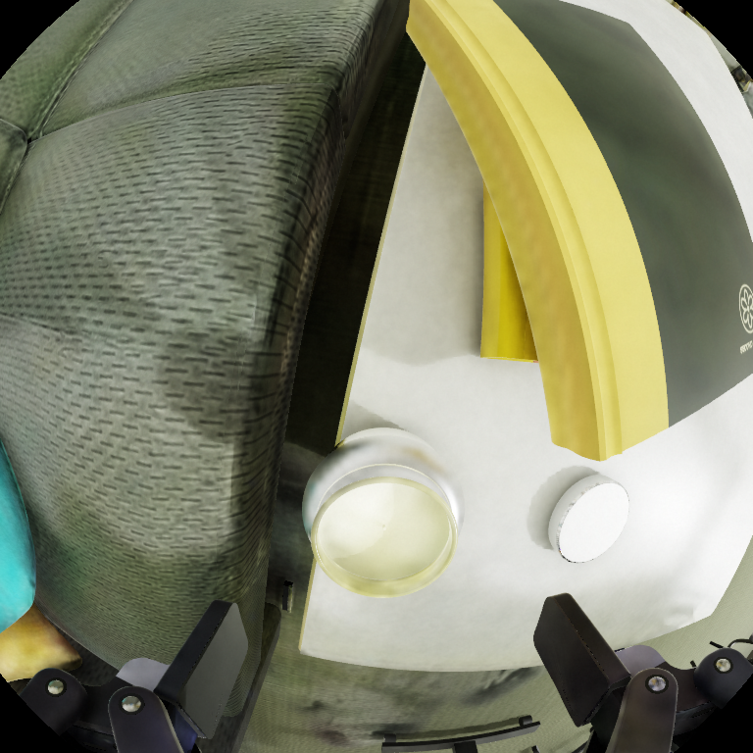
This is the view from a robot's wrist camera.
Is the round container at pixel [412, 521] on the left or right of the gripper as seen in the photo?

right

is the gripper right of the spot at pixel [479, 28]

No.

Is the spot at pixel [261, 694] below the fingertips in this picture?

Yes.

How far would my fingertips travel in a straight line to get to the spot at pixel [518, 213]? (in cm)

14.6

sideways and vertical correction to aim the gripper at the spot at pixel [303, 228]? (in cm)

left 7.0 / up 19.4

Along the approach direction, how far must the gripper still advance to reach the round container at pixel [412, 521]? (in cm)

5.3

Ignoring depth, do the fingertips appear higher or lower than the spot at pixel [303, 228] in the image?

Lower.

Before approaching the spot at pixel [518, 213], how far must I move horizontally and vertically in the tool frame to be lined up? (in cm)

right 5.0 / up 13.3

